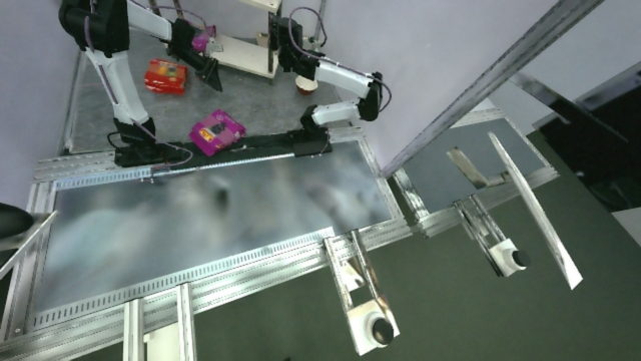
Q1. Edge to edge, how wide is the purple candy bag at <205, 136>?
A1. That'd be about 177 mm.

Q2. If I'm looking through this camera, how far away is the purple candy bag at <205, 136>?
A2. Close to 769 mm.

